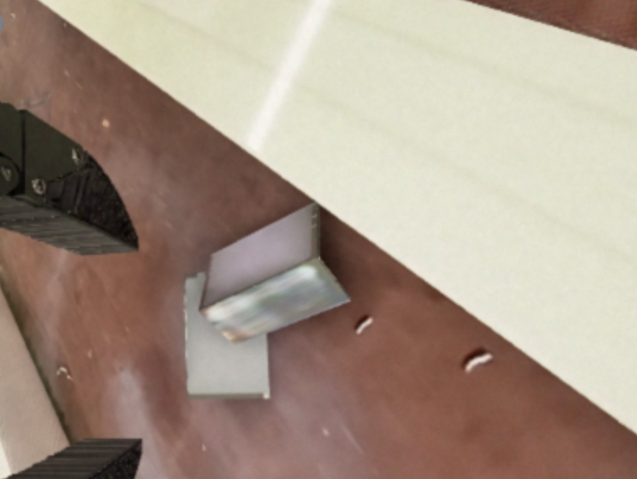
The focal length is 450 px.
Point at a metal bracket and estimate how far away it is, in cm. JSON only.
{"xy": [273, 294], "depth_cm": 17.5}
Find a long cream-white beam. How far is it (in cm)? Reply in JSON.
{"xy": [496, 147], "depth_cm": 10.9}
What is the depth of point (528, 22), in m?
0.10
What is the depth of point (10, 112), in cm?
11.5
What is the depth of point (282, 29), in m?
0.15
